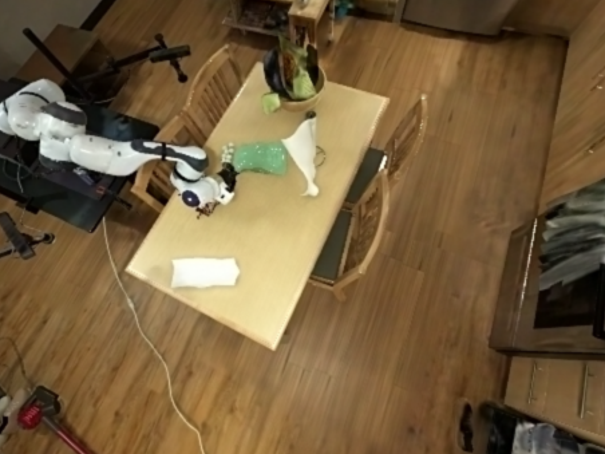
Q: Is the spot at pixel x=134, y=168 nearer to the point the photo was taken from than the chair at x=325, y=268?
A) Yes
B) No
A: A) Yes
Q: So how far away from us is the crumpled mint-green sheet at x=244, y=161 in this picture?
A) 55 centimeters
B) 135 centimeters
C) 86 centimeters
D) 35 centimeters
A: B) 135 centimeters
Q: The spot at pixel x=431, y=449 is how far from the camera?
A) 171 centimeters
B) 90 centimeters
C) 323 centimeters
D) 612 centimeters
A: A) 171 centimeters
